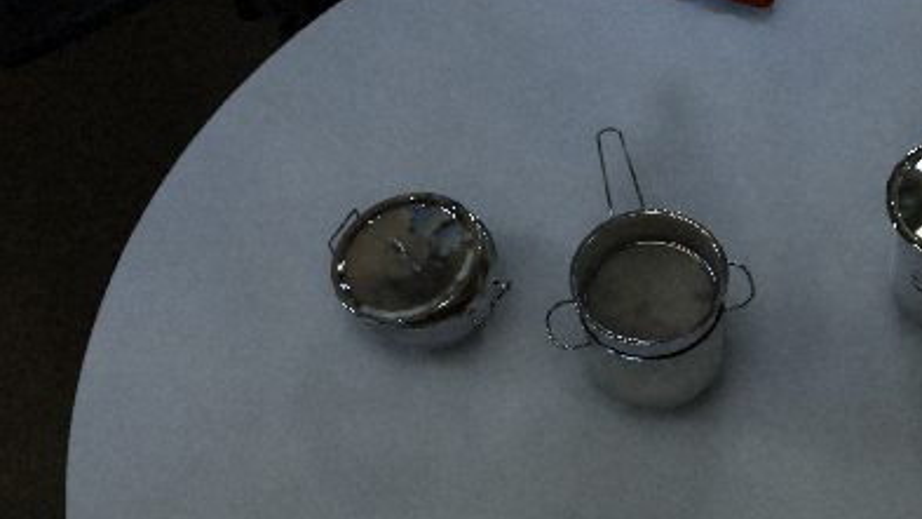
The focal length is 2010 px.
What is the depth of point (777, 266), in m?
1.365
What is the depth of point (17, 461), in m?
2.083
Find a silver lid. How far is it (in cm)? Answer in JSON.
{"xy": [402, 271], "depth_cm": 130.2}
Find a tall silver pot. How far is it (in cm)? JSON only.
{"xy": [639, 372], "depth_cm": 125.8}
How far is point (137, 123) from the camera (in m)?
2.346
